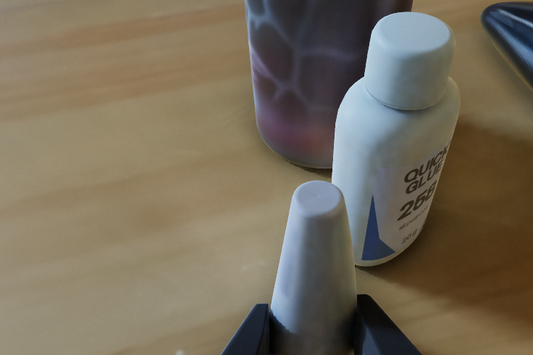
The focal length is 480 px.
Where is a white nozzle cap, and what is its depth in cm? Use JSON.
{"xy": [301, 309], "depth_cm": 9.8}
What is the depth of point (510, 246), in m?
0.147
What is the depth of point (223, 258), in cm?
14.2
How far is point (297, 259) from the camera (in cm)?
8.9
